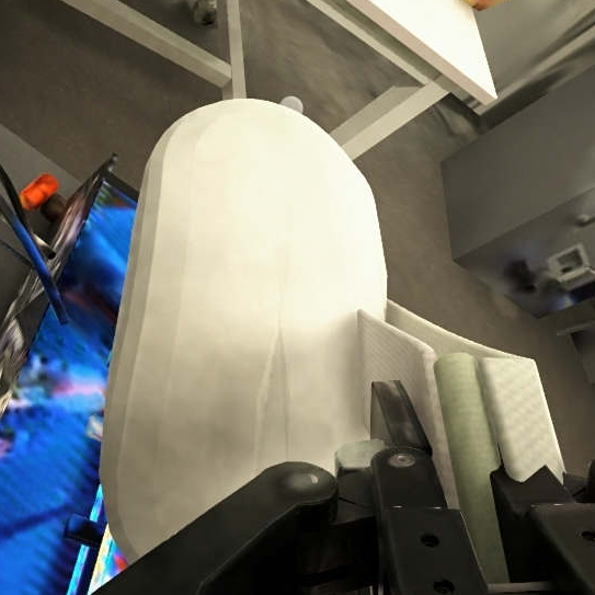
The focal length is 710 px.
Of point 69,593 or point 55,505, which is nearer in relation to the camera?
point 69,593

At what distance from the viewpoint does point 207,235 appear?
9.24 inches

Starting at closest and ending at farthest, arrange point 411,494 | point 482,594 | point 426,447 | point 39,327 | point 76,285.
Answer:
point 482,594
point 411,494
point 426,447
point 39,327
point 76,285

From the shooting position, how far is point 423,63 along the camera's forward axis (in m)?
1.200

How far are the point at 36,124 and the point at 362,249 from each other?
4.748 feet

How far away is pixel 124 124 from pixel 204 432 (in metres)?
1.623

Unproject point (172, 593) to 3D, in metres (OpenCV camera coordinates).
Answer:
(-0.017, 0.039, 0.093)

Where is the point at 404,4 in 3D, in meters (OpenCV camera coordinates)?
(0.170, -0.463, 1.129)

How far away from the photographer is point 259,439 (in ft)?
0.742

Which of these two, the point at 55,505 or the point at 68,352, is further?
the point at 68,352

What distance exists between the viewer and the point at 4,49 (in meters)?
1.557

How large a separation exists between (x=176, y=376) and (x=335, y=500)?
0.358 ft

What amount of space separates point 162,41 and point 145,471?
1.573 m

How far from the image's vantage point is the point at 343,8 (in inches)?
42.59

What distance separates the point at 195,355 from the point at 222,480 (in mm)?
40

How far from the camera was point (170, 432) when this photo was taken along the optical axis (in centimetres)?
21.5

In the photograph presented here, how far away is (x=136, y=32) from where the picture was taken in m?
1.597

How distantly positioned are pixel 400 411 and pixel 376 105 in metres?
1.244

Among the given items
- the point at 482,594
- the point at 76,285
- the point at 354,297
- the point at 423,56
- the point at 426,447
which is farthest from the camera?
the point at 423,56

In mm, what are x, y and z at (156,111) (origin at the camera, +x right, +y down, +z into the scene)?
(-363, -478, 1823)

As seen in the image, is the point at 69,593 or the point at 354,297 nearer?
the point at 354,297

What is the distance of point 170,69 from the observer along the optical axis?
1.931m

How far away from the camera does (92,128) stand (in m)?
1.645
